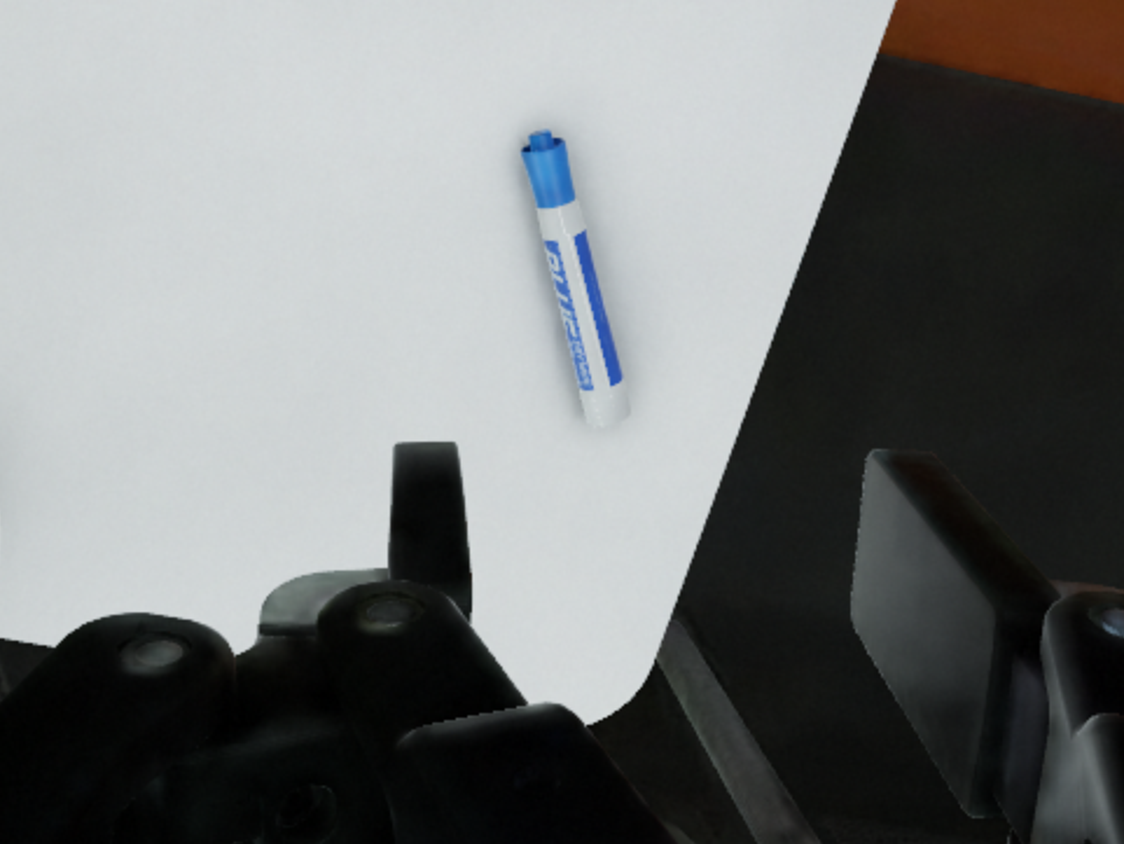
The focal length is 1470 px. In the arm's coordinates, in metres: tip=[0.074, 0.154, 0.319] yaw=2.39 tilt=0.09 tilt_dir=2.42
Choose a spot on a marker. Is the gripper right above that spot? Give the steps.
Marker: pixel (594, 349)
Where the gripper would land: (381, 54)
Error right in the picture ~ 0.084 m
Error up in the picture ~ -0.112 m
Picture right, in the arm's axes = (cos(yaw), sin(yaw)) = (cos(2.39), sin(2.39)) = (-0.731, 0.683)
Picture up, in the arm's axes = (-sin(yaw), cos(yaw)) = (-0.683, -0.731)
Move = error right * picture right + error up * picture up = 0.084 * (-0.731, 0.683) + (-0.112) * (-0.683, -0.731) = (0.015, 0.139) m
Goal = tip + move = (0.074, 0.154) + (0.015, 0.139) = (0.089, 0.293) m
Distance to move = sqrt(0.015**2 + 0.139**2) = 0.140 m
Lined up (within 0.02 m)? 0.140 >= 0.02, so no
